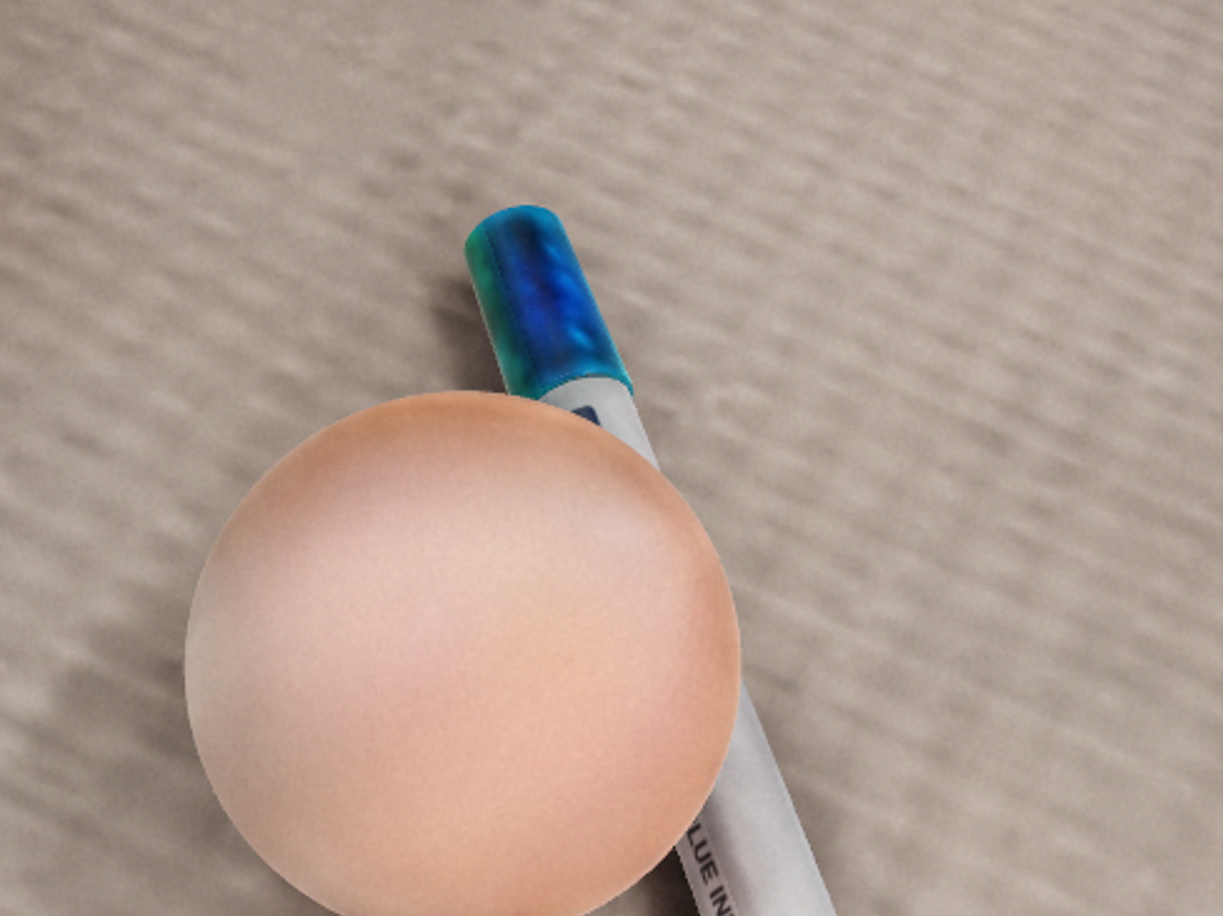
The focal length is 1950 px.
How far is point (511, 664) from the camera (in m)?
0.190
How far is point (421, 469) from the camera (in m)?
0.198
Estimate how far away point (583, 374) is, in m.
0.263
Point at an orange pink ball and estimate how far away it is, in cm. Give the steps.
Position in the image: (398, 739)
Endpoints: (185, 666), (740, 666)
Apparent size = 740 - 185 = 555 px
True size: about 5.8 cm
Distance from the camera = focal length * true size / apparent size = 1950 * 5.8 / 555 = 20.4 cm
